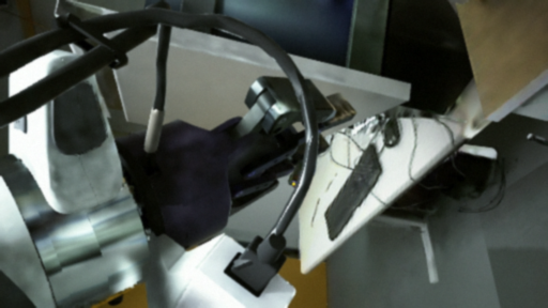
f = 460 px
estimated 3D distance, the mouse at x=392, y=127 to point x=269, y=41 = 138.4 cm
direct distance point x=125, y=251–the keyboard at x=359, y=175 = 151.7 cm
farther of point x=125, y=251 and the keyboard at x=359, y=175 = the keyboard at x=359, y=175
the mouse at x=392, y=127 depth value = 147.8 cm
